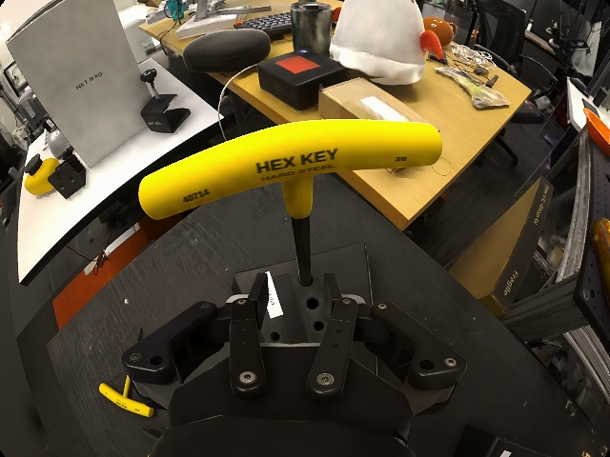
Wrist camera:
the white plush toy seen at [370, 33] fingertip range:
14.0in
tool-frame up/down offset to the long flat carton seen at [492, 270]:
3.8in down
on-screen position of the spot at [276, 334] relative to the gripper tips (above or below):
below
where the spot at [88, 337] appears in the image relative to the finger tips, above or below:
below
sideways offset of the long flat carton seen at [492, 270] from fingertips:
14.1in right
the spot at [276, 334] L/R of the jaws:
left
